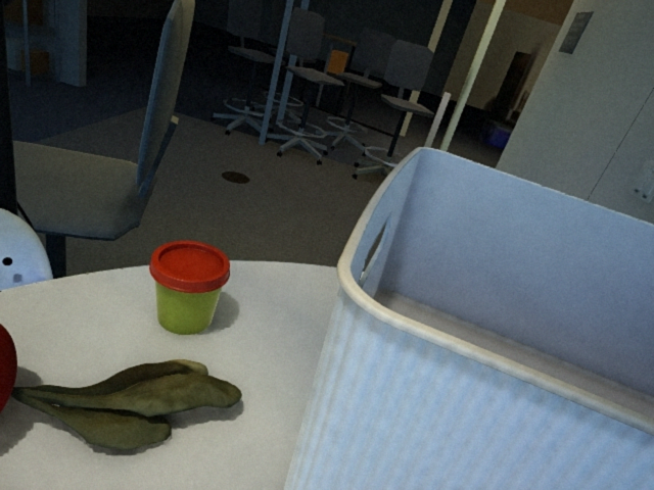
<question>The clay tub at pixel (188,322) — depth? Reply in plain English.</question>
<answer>That's 328mm.</answer>
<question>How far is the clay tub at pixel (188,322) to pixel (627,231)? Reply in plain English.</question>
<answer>369mm</answer>
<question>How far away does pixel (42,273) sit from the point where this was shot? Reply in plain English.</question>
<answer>Looks like 403mm.</answer>
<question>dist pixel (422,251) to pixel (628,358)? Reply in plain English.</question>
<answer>approx 215mm</answer>
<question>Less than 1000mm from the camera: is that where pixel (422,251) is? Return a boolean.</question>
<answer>true</answer>
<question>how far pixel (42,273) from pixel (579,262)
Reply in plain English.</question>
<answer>roughly 489mm</answer>
